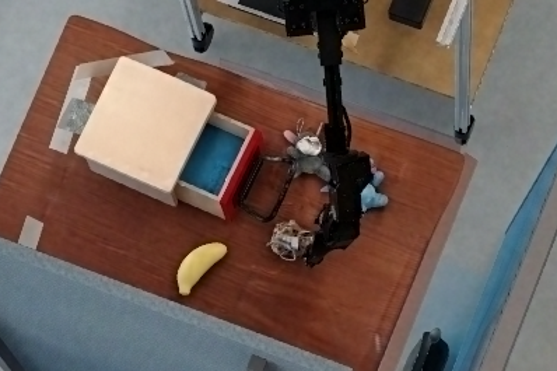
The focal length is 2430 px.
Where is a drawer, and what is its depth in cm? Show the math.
Position in the image: (231, 203)
Edge pixels: (218, 216), (257, 129)
Span in pixels = sqrt((257 - 218)**2 + (216 - 129)**2) = 95 px
Actual span ~ 13.6 cm
Depth = focal length * actual span / span in pixels = 2430 * 13.6 / 95 = 347.9 cm
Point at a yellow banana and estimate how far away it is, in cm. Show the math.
Position in the image: (212, 251)
Edge pixels: (179, 283), (217, 242)
Span in pixels = sqrt((217 - 179)**2 + (283 - 242)**2) = 56 px
Actual span ~ 8.0 cm
Depth = focal length * actual span / span in pixels = 2430 * 8.0 / 56 = 347.1 cm
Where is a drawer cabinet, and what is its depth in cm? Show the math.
Position in the image: (160, 118)
Edge pixels: (122, 183), (169, 75)
Span in pixels = sqrt((169 - 122)**2 + (183 - 75)**2) = 118 px
Actual span ~ 16.7 cm
Depth = focal length * actual span / span in pixels = 2430 * 16.7 / 118 = 343.9 cm
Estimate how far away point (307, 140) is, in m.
3.365
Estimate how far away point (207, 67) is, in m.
3.451
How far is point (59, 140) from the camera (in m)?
3.447
